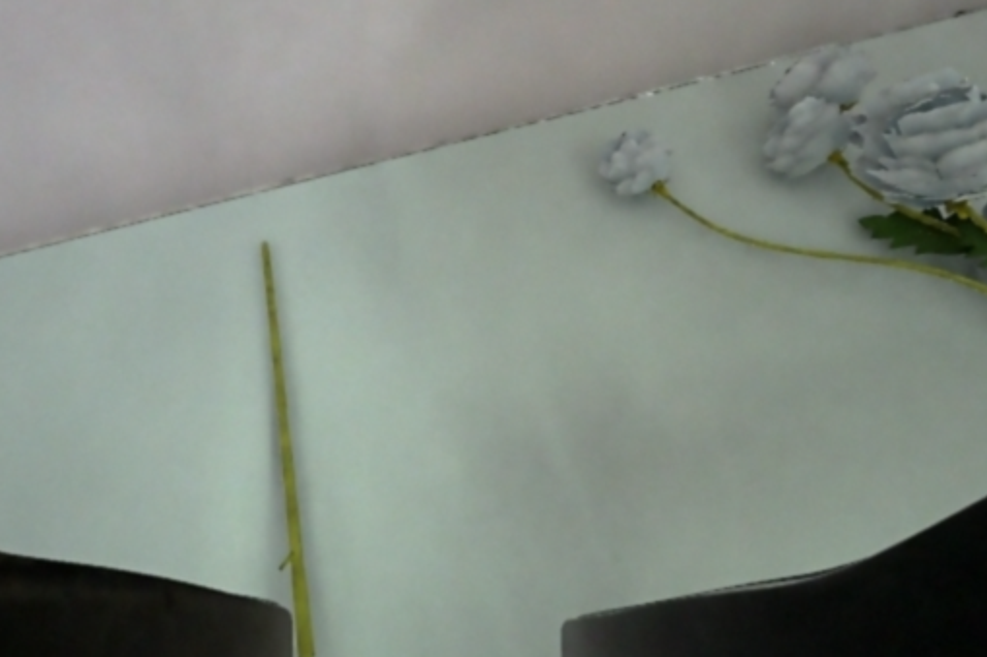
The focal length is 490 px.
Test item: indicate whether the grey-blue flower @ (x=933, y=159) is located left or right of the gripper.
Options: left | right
right
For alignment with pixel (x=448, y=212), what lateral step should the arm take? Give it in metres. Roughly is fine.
0.01 metres right
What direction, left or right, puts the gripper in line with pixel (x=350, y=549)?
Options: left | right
left
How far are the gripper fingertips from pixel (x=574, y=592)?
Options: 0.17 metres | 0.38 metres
0.17 metres
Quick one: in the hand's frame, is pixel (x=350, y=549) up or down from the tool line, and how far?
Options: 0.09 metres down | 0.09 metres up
0.09 metres down
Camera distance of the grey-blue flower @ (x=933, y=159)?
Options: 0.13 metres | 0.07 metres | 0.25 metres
0.25 metres
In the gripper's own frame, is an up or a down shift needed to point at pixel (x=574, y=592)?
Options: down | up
down
